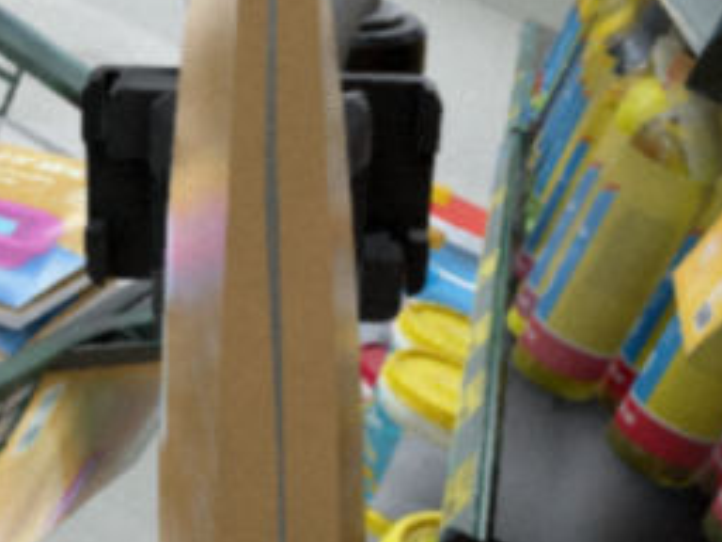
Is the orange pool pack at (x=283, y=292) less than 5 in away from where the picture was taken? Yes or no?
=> Yes.
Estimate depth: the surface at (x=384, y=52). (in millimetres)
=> 473
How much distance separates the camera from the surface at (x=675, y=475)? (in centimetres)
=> 107.7
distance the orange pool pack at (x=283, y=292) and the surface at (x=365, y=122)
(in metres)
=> 0.283
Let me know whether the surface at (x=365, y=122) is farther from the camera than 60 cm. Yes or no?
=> No.
